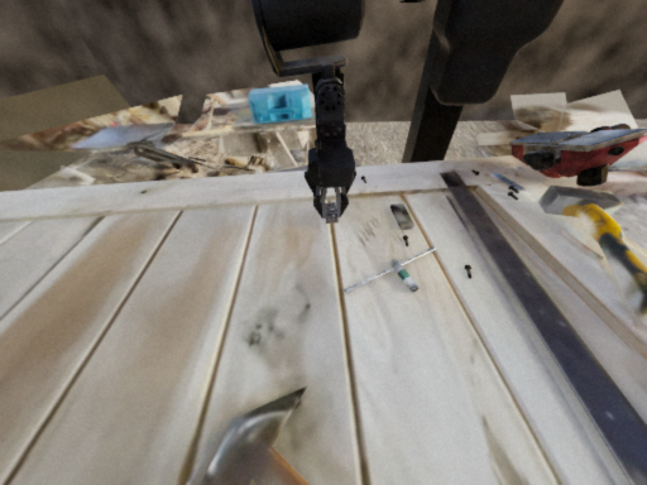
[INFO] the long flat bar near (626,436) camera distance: 22 centimetres.
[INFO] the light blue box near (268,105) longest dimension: 43 centimetres.
